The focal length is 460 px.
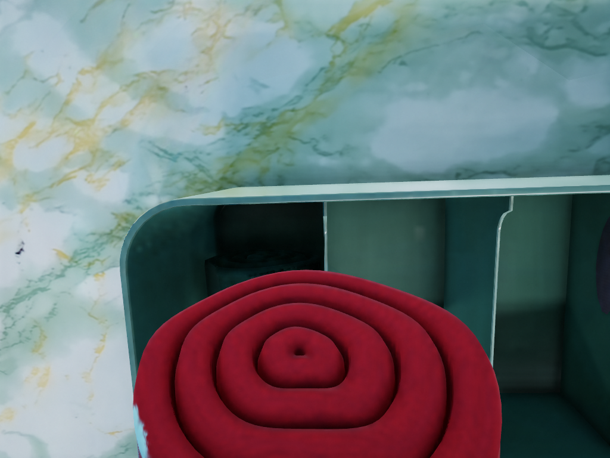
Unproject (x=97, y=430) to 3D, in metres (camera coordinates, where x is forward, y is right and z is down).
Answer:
(0.253, -0.114, 0.111)

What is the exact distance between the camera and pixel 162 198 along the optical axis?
9.02 inches

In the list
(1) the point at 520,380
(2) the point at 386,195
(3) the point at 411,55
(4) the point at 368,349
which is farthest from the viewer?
(1) the point at 520,380

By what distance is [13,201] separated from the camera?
23.3cm

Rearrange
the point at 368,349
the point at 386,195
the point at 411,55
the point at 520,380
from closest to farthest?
the point at 368,349 < the point at 386,195 < the point at 411,55 < the point at 520,380

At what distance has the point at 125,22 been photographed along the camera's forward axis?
0.21 meters

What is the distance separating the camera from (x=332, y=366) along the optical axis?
0.06 m

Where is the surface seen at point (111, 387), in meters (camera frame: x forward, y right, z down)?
(0.248, -0.105, 0.086)

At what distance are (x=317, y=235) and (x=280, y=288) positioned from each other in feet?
0.48

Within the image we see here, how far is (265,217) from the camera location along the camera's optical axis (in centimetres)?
22.5

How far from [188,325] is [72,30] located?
201mm

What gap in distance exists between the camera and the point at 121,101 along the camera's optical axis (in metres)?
0.22

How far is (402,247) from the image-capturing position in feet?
0.74

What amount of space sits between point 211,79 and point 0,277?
5.94 inches

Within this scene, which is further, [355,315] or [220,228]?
[220,228]

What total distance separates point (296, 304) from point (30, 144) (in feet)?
0.69

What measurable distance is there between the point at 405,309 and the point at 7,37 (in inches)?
9.33

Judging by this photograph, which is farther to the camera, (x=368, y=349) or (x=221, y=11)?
(x=221, y=11)

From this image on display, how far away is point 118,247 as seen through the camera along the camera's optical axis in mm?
234

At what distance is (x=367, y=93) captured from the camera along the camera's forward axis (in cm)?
21.6

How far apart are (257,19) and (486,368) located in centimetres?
19.5

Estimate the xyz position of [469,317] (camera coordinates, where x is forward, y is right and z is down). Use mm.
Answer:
(187, 67, 36)

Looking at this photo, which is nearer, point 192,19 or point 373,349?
point 373,349
